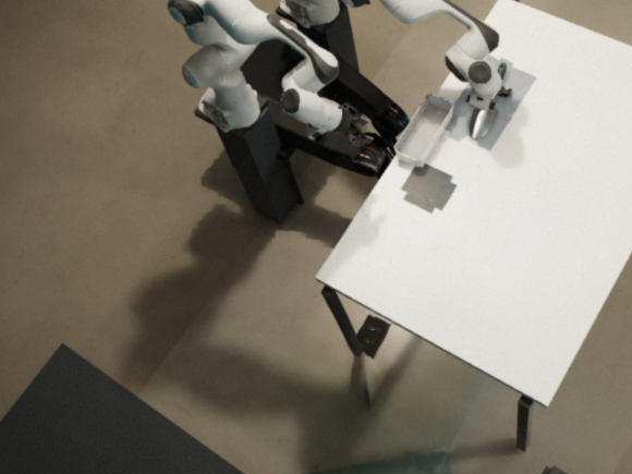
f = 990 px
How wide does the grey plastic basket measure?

0.11 m wide.

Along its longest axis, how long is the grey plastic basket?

I'd put the grey plastic basket at 0.25 m.

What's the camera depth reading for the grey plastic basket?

About 3.26 m from the camera.

